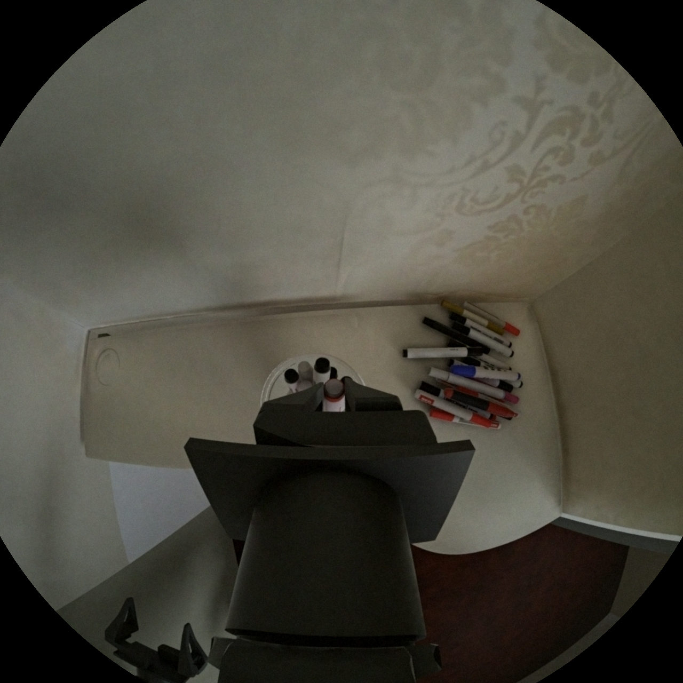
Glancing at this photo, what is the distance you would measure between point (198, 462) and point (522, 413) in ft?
1.705

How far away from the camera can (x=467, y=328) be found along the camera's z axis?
17.03 inches

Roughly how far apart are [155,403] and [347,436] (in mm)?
419

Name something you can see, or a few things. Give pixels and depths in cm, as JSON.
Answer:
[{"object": "black capped white marker", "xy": [455, 353], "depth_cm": 40.9}]

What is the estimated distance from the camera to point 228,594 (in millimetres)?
752

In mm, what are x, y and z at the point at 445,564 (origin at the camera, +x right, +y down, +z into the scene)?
(565, 1210, 1040)

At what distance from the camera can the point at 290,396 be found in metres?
0.128

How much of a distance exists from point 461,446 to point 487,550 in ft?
5.655

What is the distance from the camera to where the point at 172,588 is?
438 mm

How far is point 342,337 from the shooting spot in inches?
16.79

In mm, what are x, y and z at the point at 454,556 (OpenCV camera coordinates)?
(617, 1168, 1057)

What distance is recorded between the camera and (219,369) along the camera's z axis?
39.5cm

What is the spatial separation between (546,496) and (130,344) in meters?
0.853

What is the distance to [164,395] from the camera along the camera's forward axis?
374 millimetres

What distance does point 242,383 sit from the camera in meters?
0.393

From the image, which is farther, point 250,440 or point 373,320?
point 373,320

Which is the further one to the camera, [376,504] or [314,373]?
[314,373]

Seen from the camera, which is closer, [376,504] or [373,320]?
[376,504]
